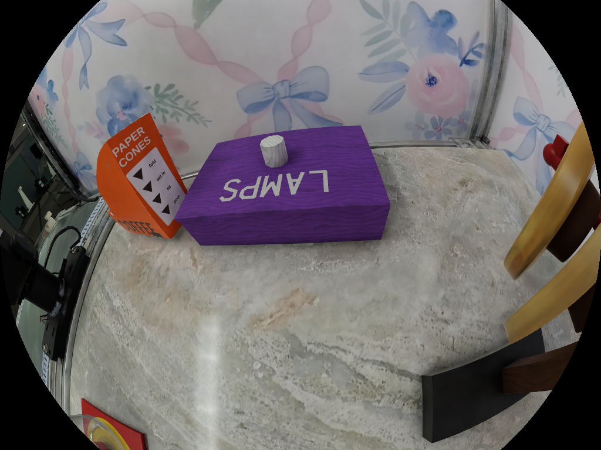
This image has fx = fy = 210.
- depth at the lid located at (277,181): 17 cm
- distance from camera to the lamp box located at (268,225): 16 cm
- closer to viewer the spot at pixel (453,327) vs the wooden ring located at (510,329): The wooden ring located at (510,329)
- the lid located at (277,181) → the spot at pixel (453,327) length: 18 cm
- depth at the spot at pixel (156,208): 18 cm
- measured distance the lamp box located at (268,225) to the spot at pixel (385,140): 29 cm
